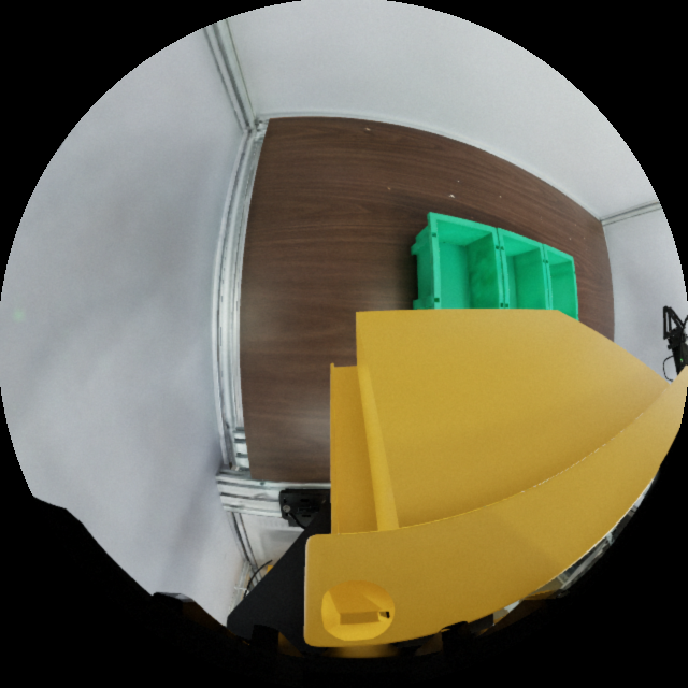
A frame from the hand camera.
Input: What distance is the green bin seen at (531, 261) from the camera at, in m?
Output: Approximately 0.32 meters.
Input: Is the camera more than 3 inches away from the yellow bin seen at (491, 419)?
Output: No
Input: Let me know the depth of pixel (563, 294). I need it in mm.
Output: Pixel (563, 294) sits about 343 millimeters away.
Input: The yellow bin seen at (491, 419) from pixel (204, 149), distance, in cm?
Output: About 46 centimeters.
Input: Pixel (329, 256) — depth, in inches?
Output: I'd say 14 inches.
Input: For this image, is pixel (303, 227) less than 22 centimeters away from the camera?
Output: No
